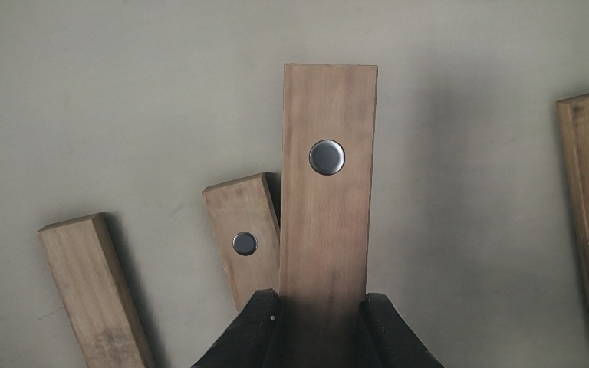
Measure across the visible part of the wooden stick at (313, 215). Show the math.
Actual size ≈ 1.8 cm
Edges: (280, 215), (369, 217)
Size in pixels = √((369 - 280)² + (217 - 215)²) = 89 px
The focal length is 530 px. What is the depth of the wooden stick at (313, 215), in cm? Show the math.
Depth = focal length × actual size / size in pixels = 530 × 1.8 / 89 = 10.7 cm
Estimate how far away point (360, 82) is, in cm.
10.1
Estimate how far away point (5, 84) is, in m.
0.152
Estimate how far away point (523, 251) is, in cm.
15.6
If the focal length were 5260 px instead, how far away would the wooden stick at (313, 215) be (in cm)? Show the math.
Depth = focal length × actual size / size in pixels = 5260 × 1.8 / 89 = 106.4 cm
